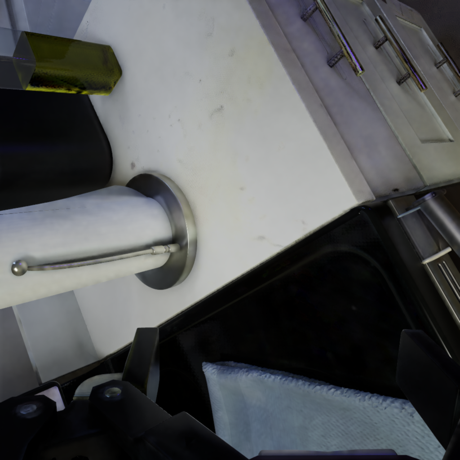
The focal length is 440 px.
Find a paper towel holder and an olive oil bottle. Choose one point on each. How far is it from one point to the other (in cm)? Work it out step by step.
Paper towel holder: pixel (186, 232), depth: about 57.4 cm
Olive oil bottle: pixel (54, 71), depth: about 57.4 cm
Difference in the image plane: about 27.4 cm
Depth difference = 57.4 - 57.4 = 0.0 cm
Total distance = sqrt(difference in the image plane^2 + depth difference^2) = sqrt(27.4^2 + 0.0^2) = 27.4 cm
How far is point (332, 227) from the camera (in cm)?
44.3
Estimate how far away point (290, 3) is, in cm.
58.1
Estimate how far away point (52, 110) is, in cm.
65.3
